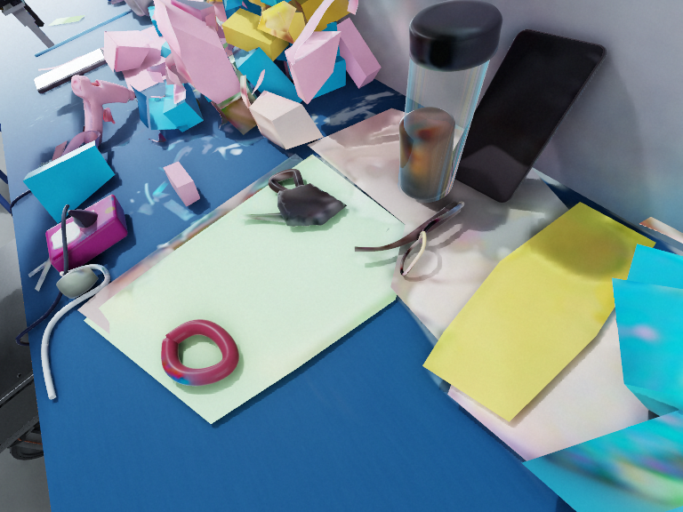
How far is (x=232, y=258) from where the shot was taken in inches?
16.93

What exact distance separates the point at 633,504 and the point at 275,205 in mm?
416

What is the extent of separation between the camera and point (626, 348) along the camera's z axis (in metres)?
0.26

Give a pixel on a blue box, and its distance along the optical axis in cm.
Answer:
[71,167], 53.0 cm

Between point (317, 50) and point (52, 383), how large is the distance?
487mm

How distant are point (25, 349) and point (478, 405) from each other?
102.8 centimetres

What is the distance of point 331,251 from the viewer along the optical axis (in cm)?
41.1

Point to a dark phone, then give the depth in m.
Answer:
(513, 130), 0.366 m

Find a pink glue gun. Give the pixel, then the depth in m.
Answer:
(97, 90), 0.605 m

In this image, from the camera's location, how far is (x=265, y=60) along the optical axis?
1.797 feet

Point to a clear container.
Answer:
(426, 141)

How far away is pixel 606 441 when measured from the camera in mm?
242

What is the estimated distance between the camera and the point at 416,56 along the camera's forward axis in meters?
0.30

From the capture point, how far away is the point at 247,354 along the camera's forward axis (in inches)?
14.06

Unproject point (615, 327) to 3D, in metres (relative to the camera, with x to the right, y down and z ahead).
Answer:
(0.230, 0.060, 0.309)

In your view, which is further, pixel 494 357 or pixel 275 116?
pixel 275 116

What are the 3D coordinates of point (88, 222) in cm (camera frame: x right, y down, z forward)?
(-31.8, -4.2, 46.1)

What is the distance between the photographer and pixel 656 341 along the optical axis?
25.0cm

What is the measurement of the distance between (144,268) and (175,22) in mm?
340

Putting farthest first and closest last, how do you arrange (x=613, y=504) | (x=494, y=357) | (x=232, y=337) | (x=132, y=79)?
(x=132, y=79) → (x=232, y=337) → (x=494, y=357) → (x=613, y=504)

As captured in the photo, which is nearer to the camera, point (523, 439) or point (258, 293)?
point (523, 439)
